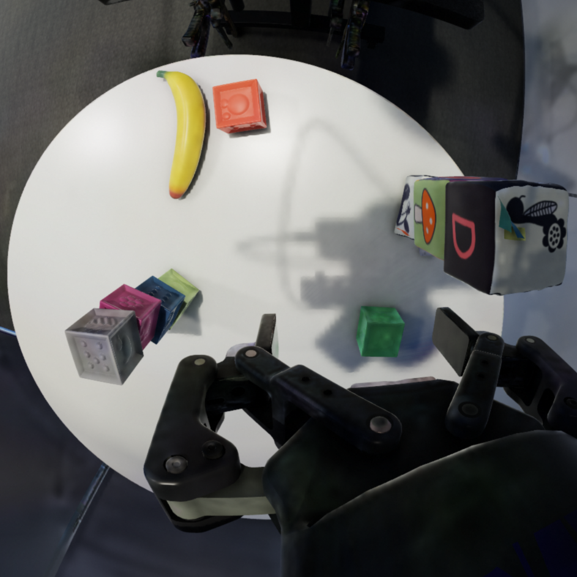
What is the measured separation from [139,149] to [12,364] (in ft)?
5.17

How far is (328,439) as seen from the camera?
73 mm

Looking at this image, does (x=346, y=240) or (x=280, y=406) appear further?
(x=346, y=240)

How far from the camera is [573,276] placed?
69.9cm

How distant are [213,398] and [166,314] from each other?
266mm

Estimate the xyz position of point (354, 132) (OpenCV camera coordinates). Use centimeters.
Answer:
(8.5, -20.2, 36.3)

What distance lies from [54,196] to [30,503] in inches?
37.31

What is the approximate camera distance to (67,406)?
1.864 feet

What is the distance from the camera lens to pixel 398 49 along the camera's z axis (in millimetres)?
880

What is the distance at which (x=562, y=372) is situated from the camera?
0.08 metres

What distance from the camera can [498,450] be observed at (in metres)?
0.03

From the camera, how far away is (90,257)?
1.437ft

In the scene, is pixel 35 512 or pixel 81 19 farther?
pixel 81 19

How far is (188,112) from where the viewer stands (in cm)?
32.8

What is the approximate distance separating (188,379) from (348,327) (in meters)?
0.39

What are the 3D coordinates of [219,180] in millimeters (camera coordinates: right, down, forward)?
(-92, -144, 392)

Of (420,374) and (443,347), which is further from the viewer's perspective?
(420,374)
